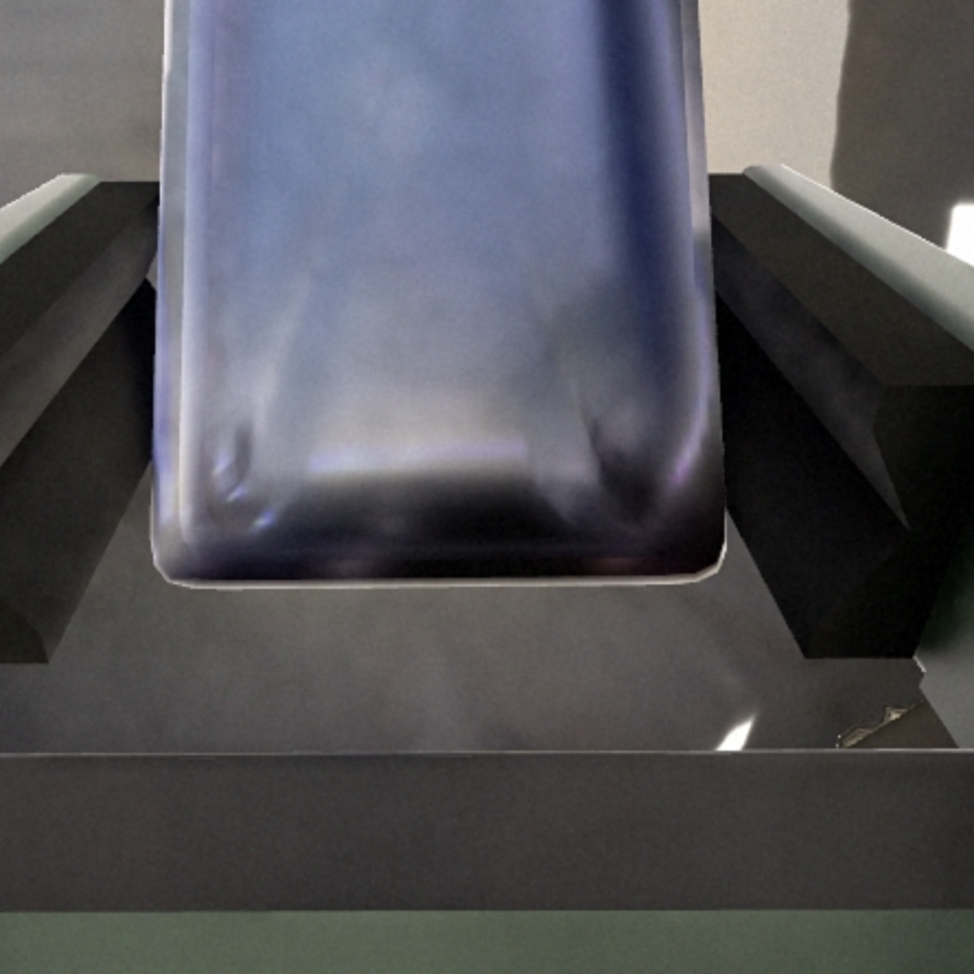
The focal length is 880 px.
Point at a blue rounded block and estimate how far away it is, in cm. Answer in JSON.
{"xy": [329, 351], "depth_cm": 8.7}
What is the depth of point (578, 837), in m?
0.03
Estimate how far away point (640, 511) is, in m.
0.08
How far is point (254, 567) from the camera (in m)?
0.08
